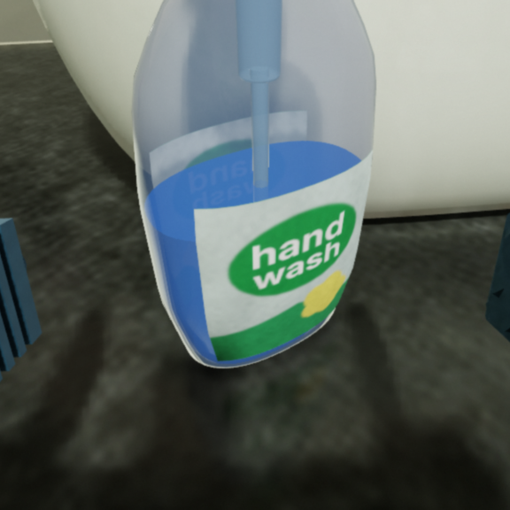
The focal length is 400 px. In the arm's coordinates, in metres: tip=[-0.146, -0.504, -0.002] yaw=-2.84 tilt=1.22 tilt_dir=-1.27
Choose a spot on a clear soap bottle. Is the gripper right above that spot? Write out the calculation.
Clear soap bottle: pixel (212, 118)
Where the gripper would land: (262, 433)
Offset right in the picture ≈ -0.008 m
Offset up in the picture ≈ 0.021 m
Picture right, in the arm's axes = (cos(yaw), sin(yaw)) = (cos(-2.84), sin(-2.84)) = (-0.955, -0.297)
Picture up, in the arm's axes = (-sin(yaw), cos(yaw)) = (0.297, -0.955)
Move = offset right * picture right + offset up * picture up = -0.008 * (-0.955, -0.297) + 0.021 * (0.297, -0.955) = (0.014, -0.018) m
New position = tip + move = (-0.146, -0.504) + (0.014, -0.018) = (-0.132, -0.522) m
Distance to move = sqrt(0.014^2 + (-0.018)^2) = 0.023 m
Lined up (within 0.02 m)? 0.023 >= 0.02, so no
